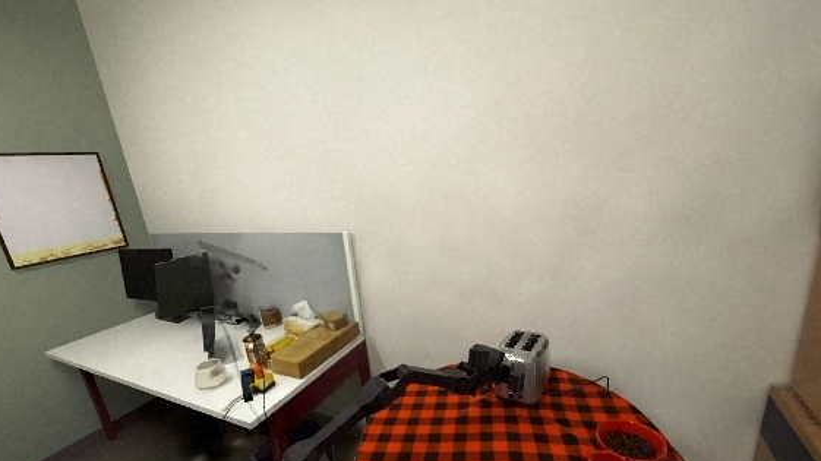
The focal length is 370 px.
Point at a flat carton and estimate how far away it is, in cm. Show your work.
Position in the image: (291, 354)
Endpoints: (276, 373), (356, 324)
Size in pixels = sqrt((356 - 276)^2 + (373 - 324)^2) = 94 px
Actual size: about 46.5 cm
Distance = focal length * actual size / size in pixels = 370 * 46.5 / 94 = 183.0 cm
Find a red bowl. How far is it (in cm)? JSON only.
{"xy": [631, 428], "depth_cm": 104.3}
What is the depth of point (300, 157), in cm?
185.6
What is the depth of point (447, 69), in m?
1.396
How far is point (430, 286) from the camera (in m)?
1.722
